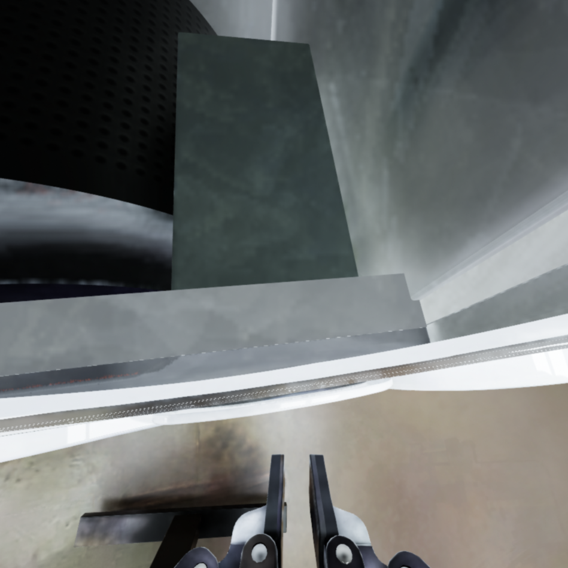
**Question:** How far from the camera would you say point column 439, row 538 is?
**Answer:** Roughly 85.7 cm

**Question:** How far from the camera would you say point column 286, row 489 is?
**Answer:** Roughly 84.2 cm

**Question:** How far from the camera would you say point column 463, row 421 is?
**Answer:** Roughly 98.0 cm

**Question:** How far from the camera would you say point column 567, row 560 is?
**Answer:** Roughly 88.8 cm

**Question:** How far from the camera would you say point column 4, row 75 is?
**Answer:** Roughly 18.2 cm

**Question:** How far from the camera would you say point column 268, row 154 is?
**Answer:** Roughly 17.9 cm

